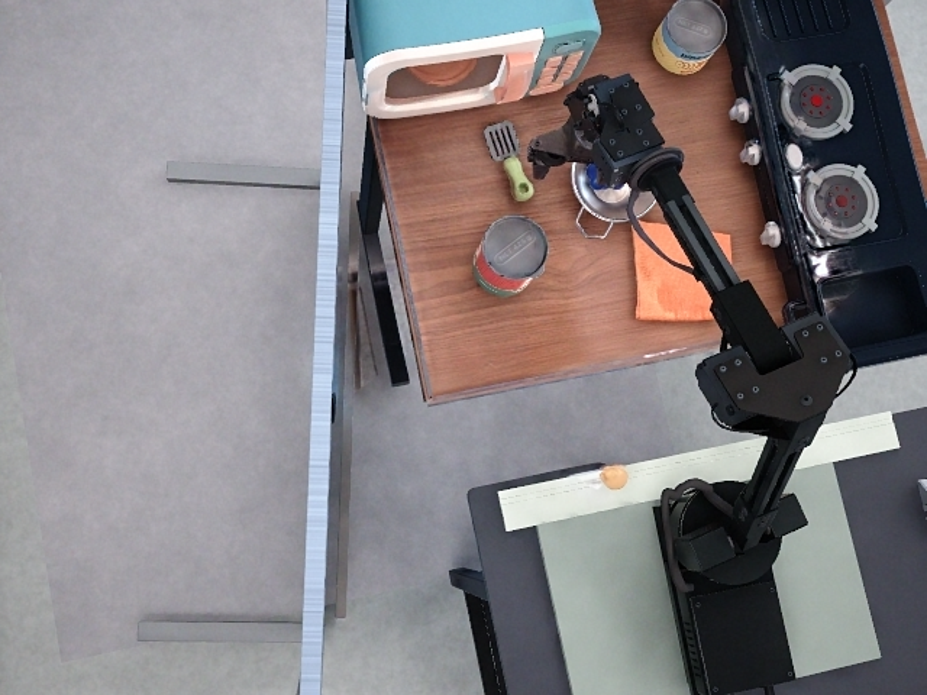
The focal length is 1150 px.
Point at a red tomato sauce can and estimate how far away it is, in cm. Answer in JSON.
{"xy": [501, 254], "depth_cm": 112.2}
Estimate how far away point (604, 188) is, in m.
1.212
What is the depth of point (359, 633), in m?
1.782
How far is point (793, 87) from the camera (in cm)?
121.8
